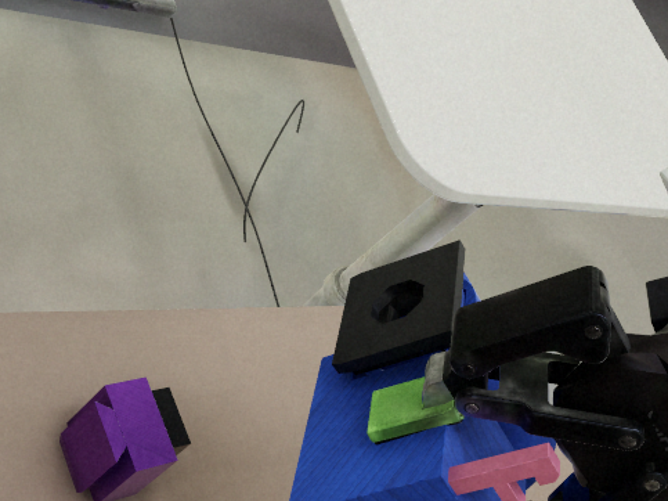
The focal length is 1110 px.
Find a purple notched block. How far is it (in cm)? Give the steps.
Pixel: (119, 457)
Opposite edges: (66, 460), (181, 416)
Apparent size = √((181 - 66)² + (460 - 416)²) = 123 px
Physical size ≈ 6.9 cm
Depth = focal length × physical size / apparent size = 1110 × 6.9 / 123 = 62.3 cm
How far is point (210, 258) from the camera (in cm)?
204.5
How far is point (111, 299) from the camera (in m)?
1.862
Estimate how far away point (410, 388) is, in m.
0.436
